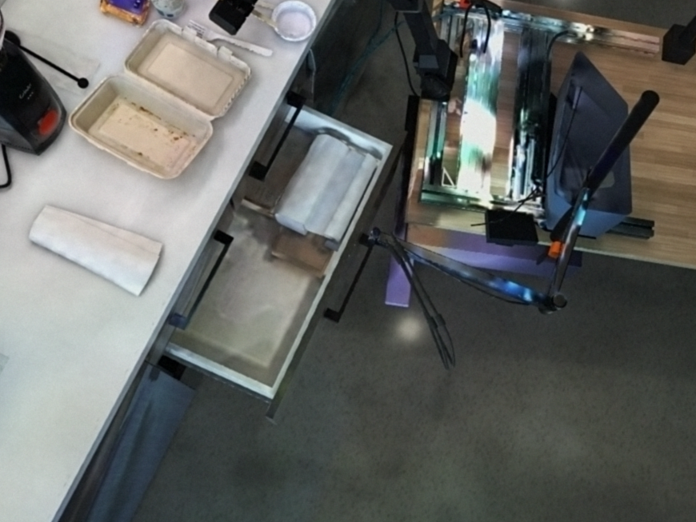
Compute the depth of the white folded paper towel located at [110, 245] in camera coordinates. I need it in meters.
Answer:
1.5 m
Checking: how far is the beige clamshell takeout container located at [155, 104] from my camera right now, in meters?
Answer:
1.6 m
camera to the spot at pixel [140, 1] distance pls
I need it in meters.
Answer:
1.6 m
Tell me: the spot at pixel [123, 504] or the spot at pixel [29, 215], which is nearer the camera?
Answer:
The spot at pixel [29, 215]
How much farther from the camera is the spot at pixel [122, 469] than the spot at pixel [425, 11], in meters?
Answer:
0.4 m
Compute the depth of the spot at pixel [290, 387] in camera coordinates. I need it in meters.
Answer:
1.8 m
